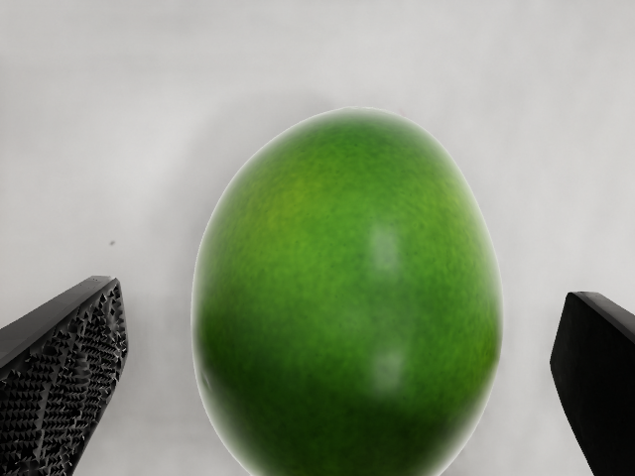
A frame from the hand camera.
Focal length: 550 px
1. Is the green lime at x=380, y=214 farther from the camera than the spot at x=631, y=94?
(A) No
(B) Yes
(A)
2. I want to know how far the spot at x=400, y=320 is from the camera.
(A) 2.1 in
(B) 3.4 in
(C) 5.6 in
(B)
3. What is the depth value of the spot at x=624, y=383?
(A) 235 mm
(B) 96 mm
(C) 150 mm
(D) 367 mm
(B)
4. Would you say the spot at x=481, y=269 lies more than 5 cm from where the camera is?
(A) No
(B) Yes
(B)
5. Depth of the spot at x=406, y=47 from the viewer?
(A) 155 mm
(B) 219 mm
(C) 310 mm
(A)
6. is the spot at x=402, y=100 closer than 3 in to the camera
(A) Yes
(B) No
(B)
